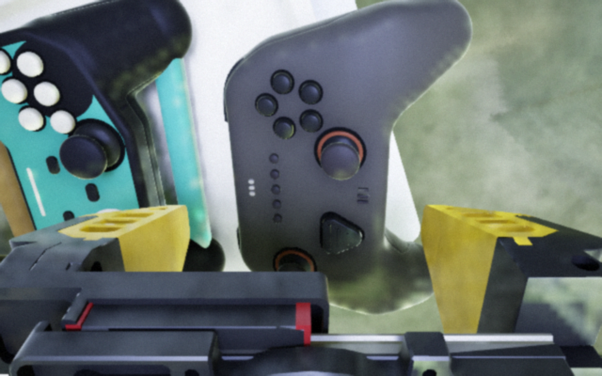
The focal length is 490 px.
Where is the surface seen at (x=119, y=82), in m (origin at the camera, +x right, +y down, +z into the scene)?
(-0.073, -0.043, 0.200)

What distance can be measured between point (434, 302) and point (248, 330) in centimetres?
89.4

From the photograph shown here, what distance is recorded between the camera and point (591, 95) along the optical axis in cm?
74.8

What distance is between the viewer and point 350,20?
0.19 metres

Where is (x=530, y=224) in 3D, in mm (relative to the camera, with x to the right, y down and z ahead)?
(64, 10, 138)

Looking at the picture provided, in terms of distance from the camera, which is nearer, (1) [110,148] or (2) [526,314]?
(2) [526,314]

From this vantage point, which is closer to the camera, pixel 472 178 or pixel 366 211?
pixel 366 211

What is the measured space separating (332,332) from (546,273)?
2.892 ft

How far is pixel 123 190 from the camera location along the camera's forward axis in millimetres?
212

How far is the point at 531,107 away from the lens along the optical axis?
754 millimetres

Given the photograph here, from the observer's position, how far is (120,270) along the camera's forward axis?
12.2 cm

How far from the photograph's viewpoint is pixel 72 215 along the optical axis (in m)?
0.22

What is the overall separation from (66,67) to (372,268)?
15.4 cm

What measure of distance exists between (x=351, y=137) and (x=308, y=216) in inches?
1.74

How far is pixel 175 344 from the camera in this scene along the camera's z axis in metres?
0.08

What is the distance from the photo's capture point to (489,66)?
0.72 metres

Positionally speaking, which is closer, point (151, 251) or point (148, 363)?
point (148, 363)

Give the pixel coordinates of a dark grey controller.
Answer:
(310, 126)
